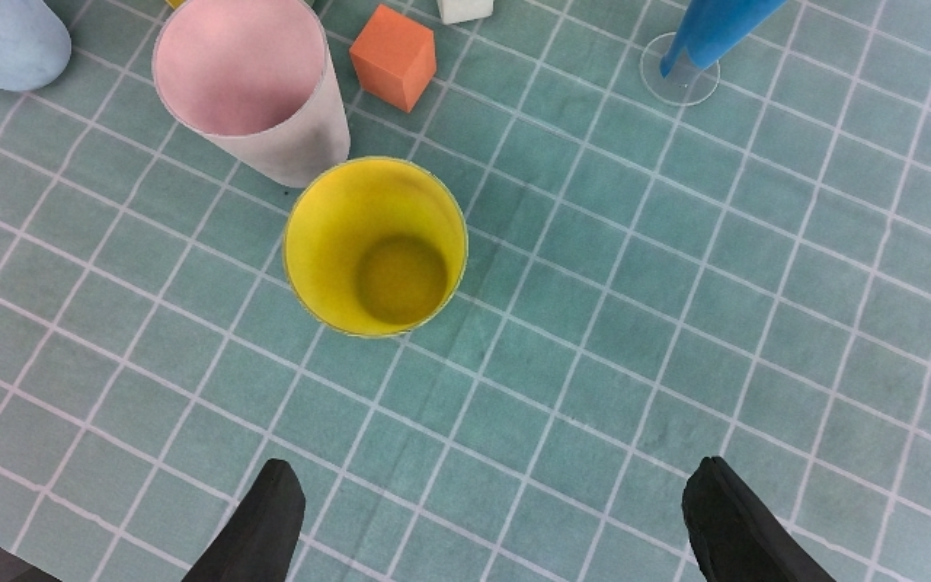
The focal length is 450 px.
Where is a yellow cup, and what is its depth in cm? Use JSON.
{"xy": [373, 266], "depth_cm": 26.3}
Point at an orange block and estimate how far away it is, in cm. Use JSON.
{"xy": [396, 57], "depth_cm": 24.9}
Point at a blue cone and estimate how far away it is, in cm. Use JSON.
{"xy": [688, 79], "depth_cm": 27.8}
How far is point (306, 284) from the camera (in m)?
0.192
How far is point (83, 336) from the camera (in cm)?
25.9
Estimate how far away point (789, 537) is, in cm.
9.3
